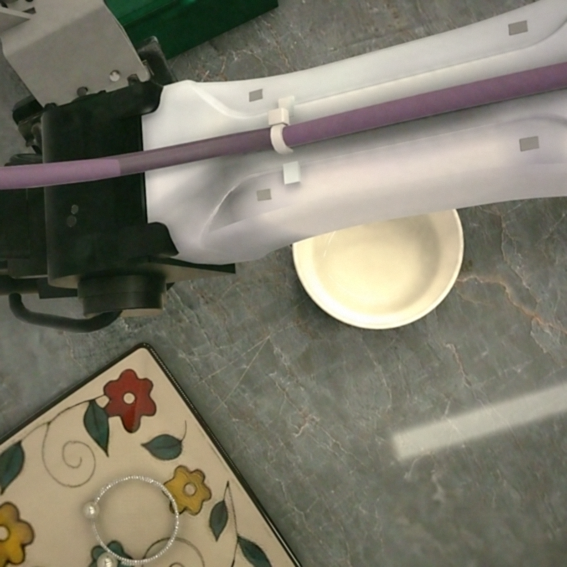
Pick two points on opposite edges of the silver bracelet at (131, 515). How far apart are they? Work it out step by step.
Physical span ≈ 6.4 cm
Edges: (121, 477), (144, 563)
Span in the image = √((144 − 121)² + (563 − 477)²) = 89 px
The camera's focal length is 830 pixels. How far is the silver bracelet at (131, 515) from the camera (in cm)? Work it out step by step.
Distance from the camera = focal length × physical span ÷ span in the image = 830 × 6.4 ÷ 89 = 59.7 cm
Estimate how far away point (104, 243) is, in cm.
30.0
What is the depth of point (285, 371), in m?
0.631
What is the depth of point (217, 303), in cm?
64.1
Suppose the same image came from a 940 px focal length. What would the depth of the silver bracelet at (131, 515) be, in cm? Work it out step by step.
Distance from the camera = focal length × physical span ÷ span in the image = 940 × 6.4 ÷ 89 = 67.6 cm
